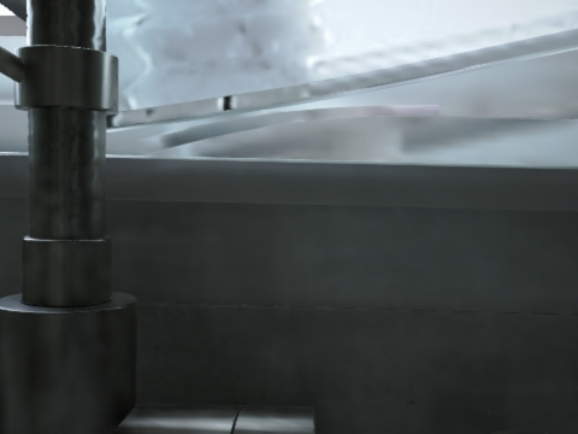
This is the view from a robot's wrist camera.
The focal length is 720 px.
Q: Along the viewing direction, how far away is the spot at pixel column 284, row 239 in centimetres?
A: 31.9 centimeters.
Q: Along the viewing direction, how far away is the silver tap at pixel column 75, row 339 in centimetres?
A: 23.3 centimeters.
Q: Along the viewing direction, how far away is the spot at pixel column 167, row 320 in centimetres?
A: 32.3 centimeters.
